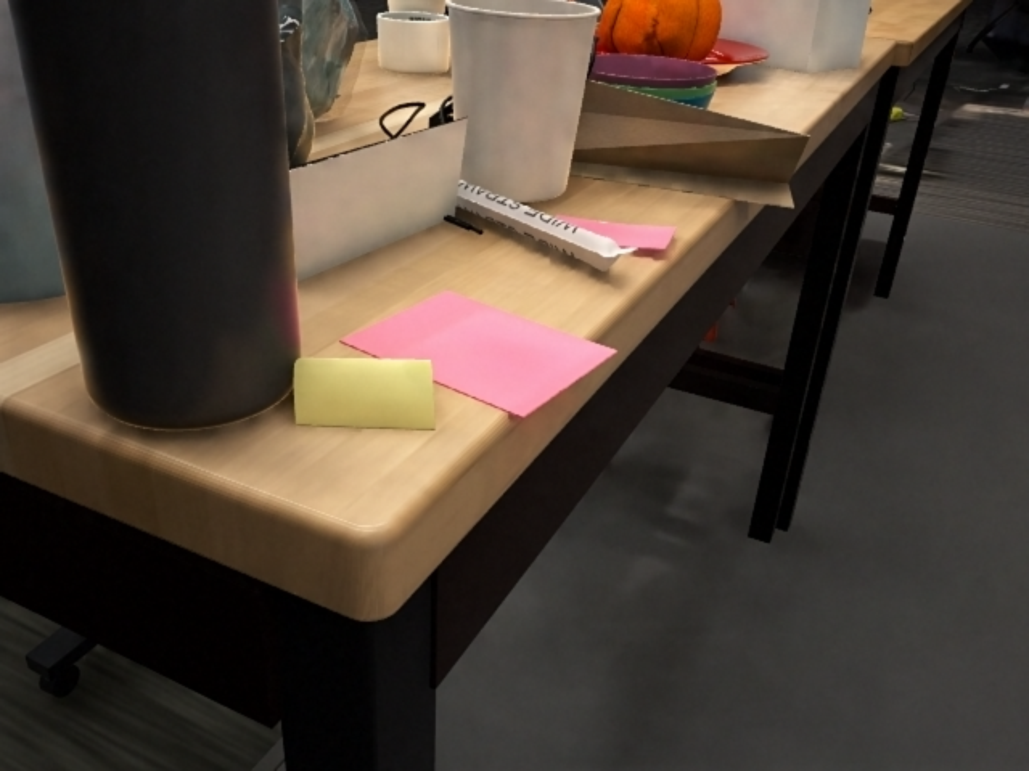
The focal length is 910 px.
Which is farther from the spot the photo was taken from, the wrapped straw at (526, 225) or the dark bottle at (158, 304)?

The wrapped straw

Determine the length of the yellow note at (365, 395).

About 5.4 centimeters

